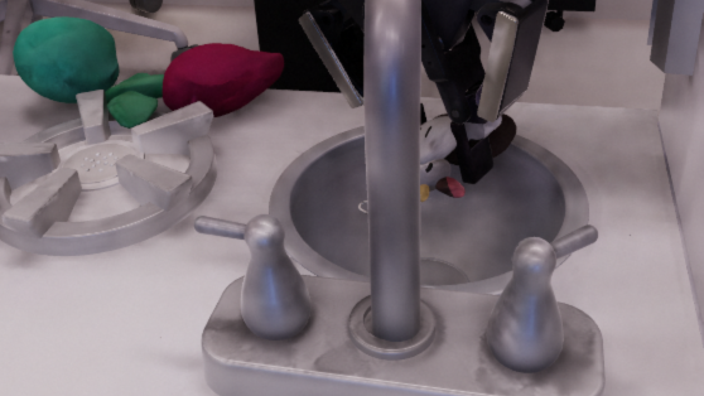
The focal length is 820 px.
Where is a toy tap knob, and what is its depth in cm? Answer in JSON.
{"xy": [533, 341], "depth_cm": 29.6}
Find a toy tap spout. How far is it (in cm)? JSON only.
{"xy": [394, 318], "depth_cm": 31.2}
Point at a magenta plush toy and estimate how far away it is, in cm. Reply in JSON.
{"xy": [210, 76], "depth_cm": 50.7}
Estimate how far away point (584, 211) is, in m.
0.41
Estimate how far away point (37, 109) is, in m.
0.56
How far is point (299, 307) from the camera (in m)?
0.33
